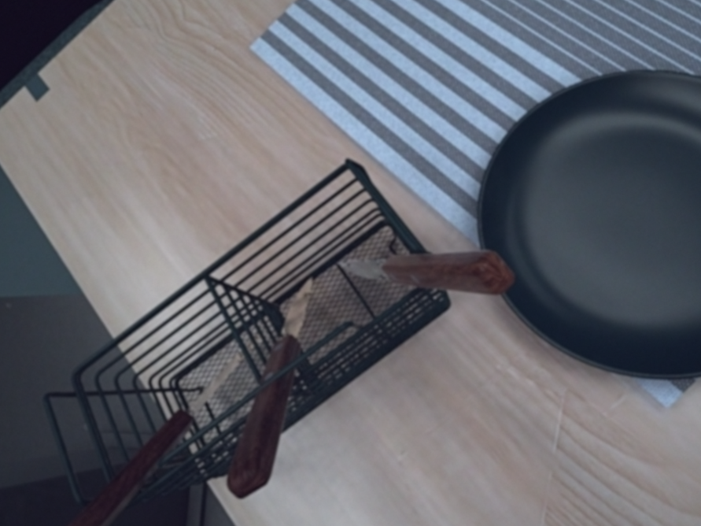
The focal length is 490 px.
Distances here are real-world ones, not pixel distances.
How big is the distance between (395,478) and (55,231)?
38.5cm

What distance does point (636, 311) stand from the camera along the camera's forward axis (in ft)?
1.038

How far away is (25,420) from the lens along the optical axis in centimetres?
73.9

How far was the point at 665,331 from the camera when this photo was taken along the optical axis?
1.010ft

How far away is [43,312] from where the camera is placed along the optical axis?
0.778m

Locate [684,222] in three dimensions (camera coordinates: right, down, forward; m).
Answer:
(0.224, -0.027, 0.321)

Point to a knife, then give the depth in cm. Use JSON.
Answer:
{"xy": [425, 271], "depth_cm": 20.5}

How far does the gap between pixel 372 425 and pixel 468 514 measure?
0.085 meters

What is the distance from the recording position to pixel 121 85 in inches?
19.76

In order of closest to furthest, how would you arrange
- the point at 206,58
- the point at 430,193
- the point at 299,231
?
the point at 430,193, the point at 299,231, the point at 206,58

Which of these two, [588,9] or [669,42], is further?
[588,9]

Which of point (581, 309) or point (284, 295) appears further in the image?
point (284, 295)

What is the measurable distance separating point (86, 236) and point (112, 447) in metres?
0.340

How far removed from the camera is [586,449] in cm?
31.6

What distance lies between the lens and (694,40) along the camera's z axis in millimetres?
355

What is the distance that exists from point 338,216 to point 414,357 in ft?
0.421

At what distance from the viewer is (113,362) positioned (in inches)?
11.73

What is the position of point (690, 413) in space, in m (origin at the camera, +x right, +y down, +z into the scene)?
(0.215, 0.095, 0.305)

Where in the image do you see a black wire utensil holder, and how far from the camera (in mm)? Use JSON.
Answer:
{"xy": [341, 381], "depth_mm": 316}
